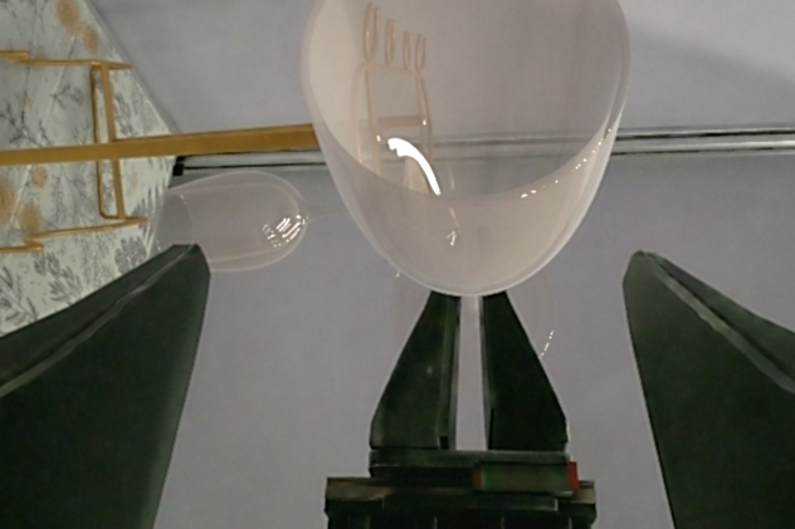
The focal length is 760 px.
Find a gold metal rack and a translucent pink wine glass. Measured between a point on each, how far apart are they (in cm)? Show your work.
Gold metal rack: at (303, 132), depth ≈ 43.4 cm
Translucent pink wine glass: at (457, 107), depth ≈ 19.1 cm
Difference across the image ≈ 8.2 cm
Depth difference = 43.4 − 19.1 = 24.3 cm
Total distance = √(difference across the image² + depth difference²) = √(8.2² + 24.3²) = 25.6 cm
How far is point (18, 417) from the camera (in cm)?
8.7
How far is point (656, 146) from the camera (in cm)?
92.9
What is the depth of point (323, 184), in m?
0.99
